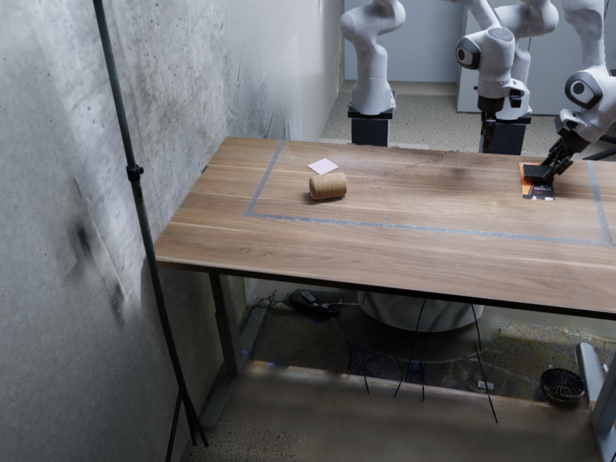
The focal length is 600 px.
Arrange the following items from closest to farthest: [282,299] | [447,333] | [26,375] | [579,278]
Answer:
[26,375] < [579,278] < [447,333] < [282,299]

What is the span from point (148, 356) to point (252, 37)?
134.0 cm

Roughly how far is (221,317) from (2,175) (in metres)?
1.172

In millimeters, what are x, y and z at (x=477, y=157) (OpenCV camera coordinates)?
(571, -248, 2033)

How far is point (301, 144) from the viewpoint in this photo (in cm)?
216.4

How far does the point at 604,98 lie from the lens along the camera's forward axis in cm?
167.6

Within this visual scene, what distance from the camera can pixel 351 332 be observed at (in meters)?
2.581

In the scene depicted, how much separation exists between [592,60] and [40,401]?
5.675 feet

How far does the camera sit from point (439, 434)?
2168 millimetres

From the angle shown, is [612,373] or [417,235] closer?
[417,235]

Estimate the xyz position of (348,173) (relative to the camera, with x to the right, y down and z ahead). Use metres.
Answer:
(0.132, -0.190, 1.992)

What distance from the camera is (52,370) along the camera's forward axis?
1.332 metres

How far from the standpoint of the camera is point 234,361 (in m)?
2.322

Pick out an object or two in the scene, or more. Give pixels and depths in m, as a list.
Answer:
- floor fan [567,385]: 2.222 m
- brown twine [331,186]: 1.839 m
- purple sticky note [321,165]: 2.034 m
- black flat box [533,172]: 1.872 m

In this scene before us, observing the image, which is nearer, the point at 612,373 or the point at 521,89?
the point at 521,89

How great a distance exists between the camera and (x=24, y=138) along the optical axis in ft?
3.821

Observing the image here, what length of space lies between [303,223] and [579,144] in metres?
0.837

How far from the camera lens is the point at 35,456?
4.281 feet
